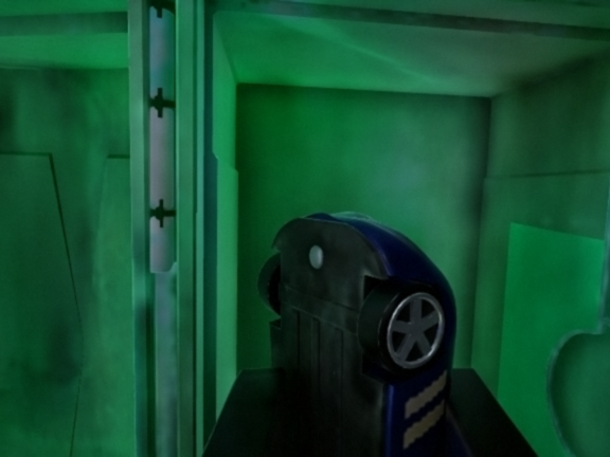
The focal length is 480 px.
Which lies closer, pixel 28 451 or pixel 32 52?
pixel 32 52

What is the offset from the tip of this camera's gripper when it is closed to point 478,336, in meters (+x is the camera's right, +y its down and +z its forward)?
(0.040, -0.001, 0.055)

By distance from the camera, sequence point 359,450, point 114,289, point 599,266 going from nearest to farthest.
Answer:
point 359,450, point 599,266, point 114,289

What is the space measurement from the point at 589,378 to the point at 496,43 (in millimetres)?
67

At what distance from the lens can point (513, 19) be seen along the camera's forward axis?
7.7 cm

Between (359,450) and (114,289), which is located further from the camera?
(114,289)

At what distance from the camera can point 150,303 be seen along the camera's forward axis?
69 millimetres

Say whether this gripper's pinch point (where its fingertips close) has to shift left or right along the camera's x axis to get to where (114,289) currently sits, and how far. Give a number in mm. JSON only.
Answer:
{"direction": "left", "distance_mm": 50}

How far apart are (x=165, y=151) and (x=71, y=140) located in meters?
0.05

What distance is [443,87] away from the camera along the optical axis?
0.12 meters

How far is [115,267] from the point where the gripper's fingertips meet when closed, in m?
0.06

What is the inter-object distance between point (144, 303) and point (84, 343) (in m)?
0.06

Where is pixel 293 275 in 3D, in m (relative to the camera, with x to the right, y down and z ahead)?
(-0.002, 0.007, 0.074)

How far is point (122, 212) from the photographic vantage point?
105mm

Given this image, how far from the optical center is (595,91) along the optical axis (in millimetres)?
88

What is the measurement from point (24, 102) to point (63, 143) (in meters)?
0.01

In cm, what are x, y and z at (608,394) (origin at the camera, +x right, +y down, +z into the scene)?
(5.7, 3.1, 8.5)

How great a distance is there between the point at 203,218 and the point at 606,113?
7.5 cm

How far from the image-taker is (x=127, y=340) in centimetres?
10.8

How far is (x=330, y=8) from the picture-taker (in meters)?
0.07

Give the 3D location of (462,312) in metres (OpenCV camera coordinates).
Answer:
(0.045, 0.024, 0.134)

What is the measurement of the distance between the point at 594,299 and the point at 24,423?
129mm

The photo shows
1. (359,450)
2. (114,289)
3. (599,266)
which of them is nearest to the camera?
(359,450)

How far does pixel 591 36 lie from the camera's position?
79 mm

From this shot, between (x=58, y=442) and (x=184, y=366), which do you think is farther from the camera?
(x=58, y=442)

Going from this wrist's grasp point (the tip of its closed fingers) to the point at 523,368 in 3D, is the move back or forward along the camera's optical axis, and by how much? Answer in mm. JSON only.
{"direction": "forward", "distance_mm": 32}

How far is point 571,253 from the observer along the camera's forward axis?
3.66 inches
